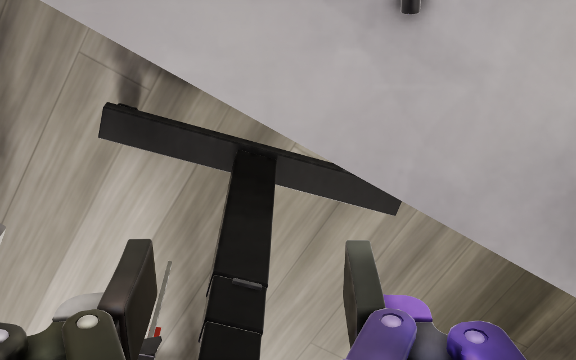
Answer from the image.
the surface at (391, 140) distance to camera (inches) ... 14
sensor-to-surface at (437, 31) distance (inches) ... 13
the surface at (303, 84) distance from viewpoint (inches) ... 13
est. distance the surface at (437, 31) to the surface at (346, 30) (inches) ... 2
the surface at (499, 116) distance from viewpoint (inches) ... 13
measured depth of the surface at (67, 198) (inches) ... 54
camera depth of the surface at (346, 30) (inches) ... 13
